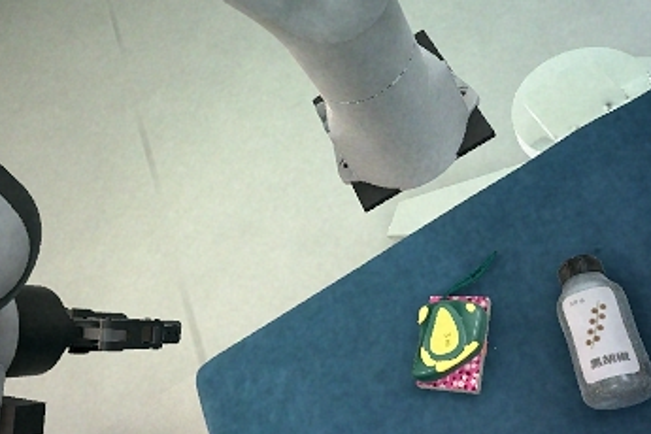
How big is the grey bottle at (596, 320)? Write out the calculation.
Physical span: about 11.6 cm
Endpoints: (581, 273), (625, 407)
Span in pixels = sqrt((625 - 581)^2 + (407 - 273)^2) = 141 px
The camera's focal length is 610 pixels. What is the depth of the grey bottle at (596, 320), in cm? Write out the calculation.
Distance = focal length * physical span / span in pixels = 610 * 11.6 / 141 = 50.2 cm
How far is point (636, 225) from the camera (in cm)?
57.4
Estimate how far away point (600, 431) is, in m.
0.515
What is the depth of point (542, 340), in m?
0.566
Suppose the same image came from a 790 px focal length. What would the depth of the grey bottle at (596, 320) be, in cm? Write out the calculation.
Distance = focal length * physical span / span in pixels = 790 * 11.6 / 141 = 65.0 cm
